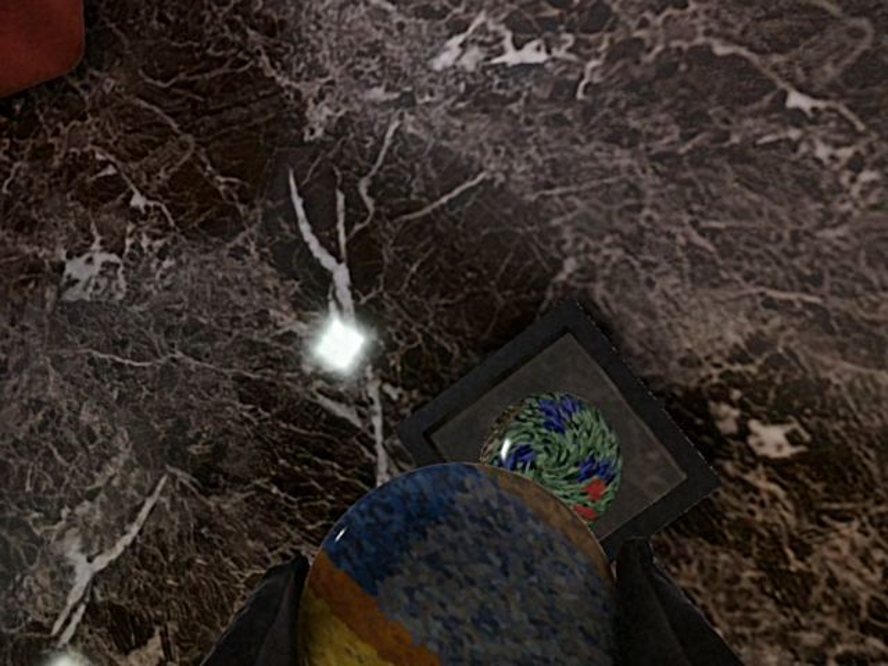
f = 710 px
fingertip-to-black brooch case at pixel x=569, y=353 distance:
13 cm
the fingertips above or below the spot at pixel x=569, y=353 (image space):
below
